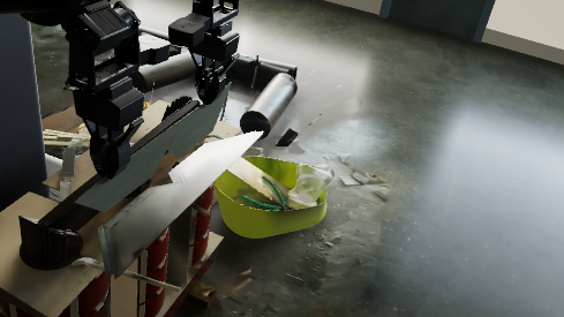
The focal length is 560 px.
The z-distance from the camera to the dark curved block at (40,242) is 90.4 centimetres.
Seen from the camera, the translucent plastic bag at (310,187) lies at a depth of 169.7 centimetres.
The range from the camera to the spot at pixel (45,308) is 87.7 centimetres.
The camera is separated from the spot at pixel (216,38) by 101.3 centimetres.
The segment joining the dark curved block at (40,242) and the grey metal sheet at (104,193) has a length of 12.8 centimetres.
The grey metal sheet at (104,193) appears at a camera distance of 89.1 centimetres.
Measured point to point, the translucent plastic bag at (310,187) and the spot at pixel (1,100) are 89.4 centimetres apart.
